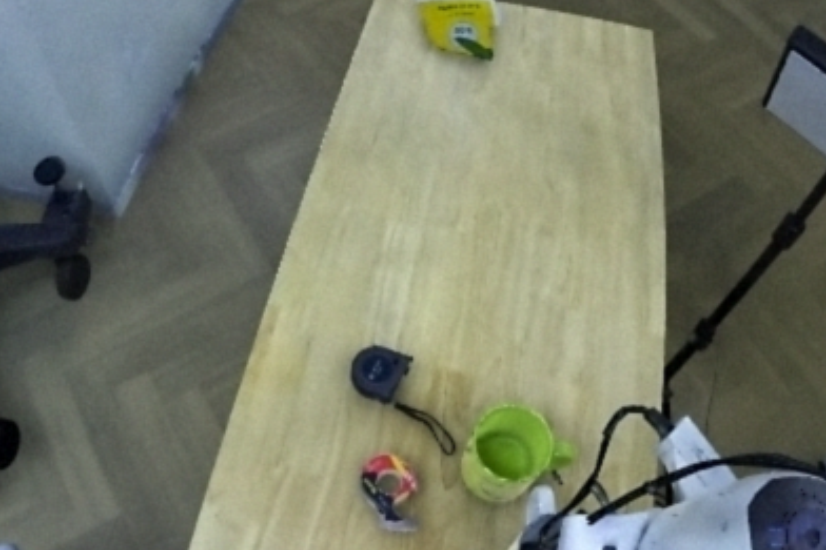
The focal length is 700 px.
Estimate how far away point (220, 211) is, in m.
1.785
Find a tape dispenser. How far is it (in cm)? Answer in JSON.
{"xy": [405, 525], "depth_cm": 73.3}
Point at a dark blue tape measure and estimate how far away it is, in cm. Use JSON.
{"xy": [380, 384], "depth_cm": 79.3}
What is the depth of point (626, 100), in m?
1.036
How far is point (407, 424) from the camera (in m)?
0.805
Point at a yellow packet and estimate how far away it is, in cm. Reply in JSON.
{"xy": [466, 9], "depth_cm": 108.0}
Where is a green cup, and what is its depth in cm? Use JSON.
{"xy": [504, 464], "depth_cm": 76.9}
